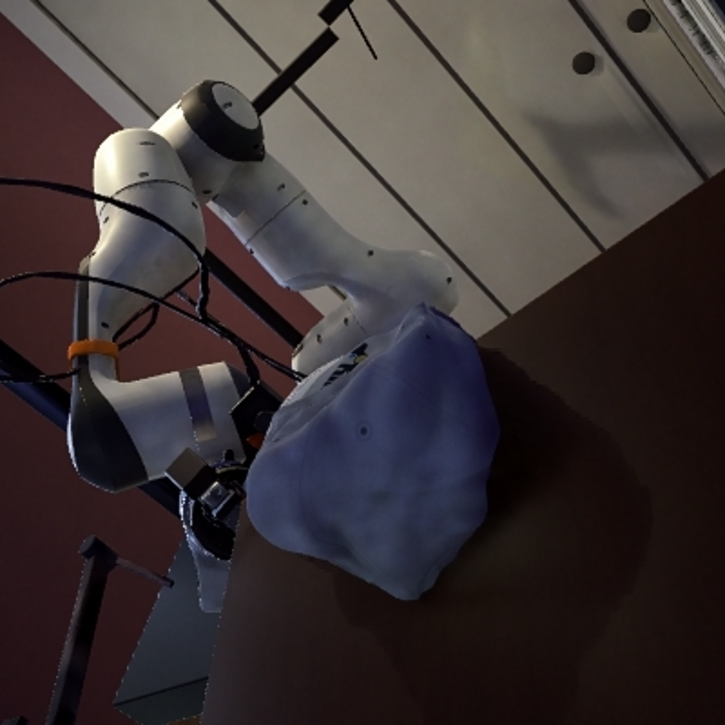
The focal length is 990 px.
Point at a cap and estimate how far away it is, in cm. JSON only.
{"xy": [376, 510], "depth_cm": 43.0}
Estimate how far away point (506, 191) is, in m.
2.38
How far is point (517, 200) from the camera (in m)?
2.40
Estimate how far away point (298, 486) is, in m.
0.43
